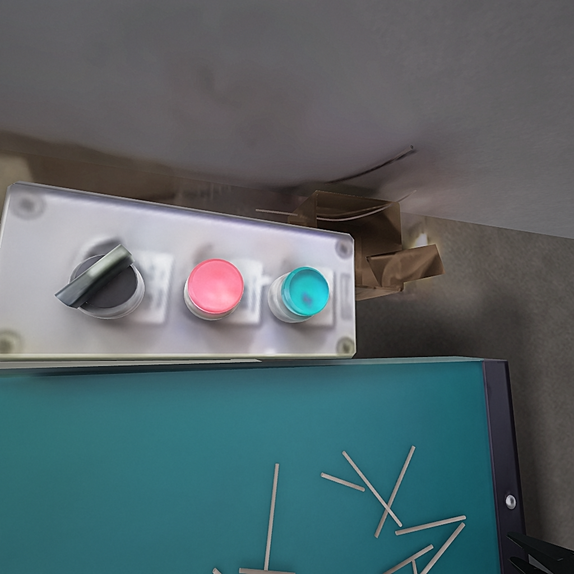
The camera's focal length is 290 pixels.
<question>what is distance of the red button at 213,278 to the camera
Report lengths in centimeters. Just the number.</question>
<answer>12.6</answer>
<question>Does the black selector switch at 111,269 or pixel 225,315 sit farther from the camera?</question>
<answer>pixel 225,315</answer>
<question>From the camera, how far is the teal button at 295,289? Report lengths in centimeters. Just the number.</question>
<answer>13.9</answer>
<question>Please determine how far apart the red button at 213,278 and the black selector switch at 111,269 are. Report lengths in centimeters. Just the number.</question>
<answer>3.8</answer>
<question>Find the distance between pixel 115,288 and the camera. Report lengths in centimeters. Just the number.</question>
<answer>12.0</answer>
